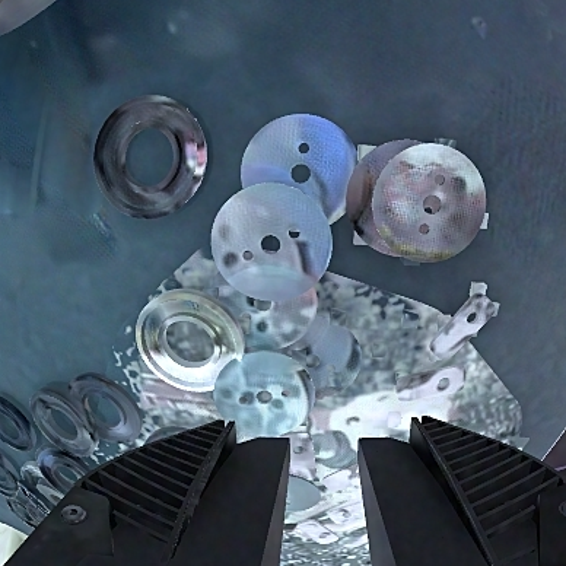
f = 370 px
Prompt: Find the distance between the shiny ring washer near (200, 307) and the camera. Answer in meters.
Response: Close to 0.144m.

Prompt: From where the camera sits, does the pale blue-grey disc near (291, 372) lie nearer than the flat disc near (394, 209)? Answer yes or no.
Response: No.

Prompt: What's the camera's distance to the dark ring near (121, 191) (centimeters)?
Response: I'd say 13.4cm.

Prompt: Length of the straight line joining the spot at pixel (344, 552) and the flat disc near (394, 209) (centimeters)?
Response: Estimated: 24.3cm.

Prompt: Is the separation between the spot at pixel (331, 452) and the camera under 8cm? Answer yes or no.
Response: No.

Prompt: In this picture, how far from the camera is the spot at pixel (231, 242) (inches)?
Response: The spot at pixel (231, 242) sits about 5.2in away.

